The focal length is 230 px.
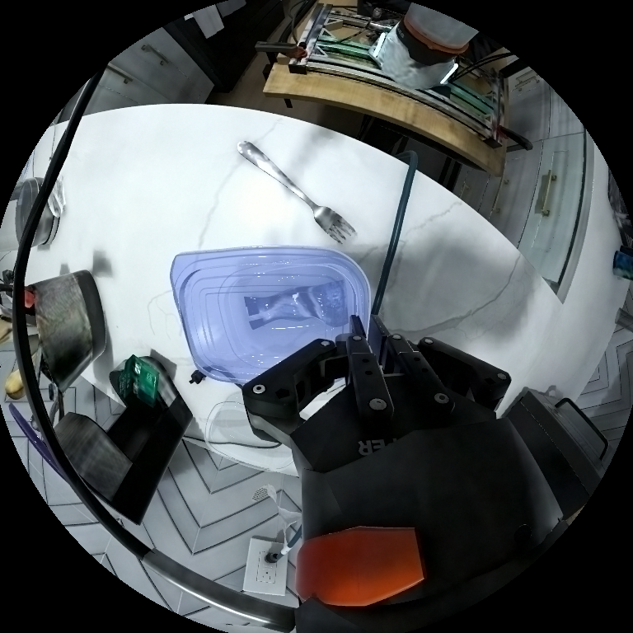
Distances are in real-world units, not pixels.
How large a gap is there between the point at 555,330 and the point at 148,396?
835mm

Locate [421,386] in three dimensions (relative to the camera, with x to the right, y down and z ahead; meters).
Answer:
(0.041, 0.027, 0.079)

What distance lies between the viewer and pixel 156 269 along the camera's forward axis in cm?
26.9

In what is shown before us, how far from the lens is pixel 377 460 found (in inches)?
1.57

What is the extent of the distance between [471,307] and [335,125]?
1.150 meters

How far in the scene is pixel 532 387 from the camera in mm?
365

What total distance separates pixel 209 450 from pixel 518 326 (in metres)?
0.703

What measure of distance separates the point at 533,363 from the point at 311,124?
616mm

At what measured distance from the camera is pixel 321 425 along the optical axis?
7.3 centimetres

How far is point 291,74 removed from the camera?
0.938 feet

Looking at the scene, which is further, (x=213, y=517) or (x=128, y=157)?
(x=213, y=517)

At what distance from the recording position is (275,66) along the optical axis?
273 millimetres

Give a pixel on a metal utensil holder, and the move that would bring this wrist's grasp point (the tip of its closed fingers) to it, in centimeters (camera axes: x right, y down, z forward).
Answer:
(62, 303), offset (-43.2, -2.7, 1.9)

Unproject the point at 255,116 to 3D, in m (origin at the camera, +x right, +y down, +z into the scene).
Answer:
(-0.076, -0.248, 0.196)

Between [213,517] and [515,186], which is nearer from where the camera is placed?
[213,517]

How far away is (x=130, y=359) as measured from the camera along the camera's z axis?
0.267 meters

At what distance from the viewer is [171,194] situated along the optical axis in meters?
0.231

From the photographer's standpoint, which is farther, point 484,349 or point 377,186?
point 484,349
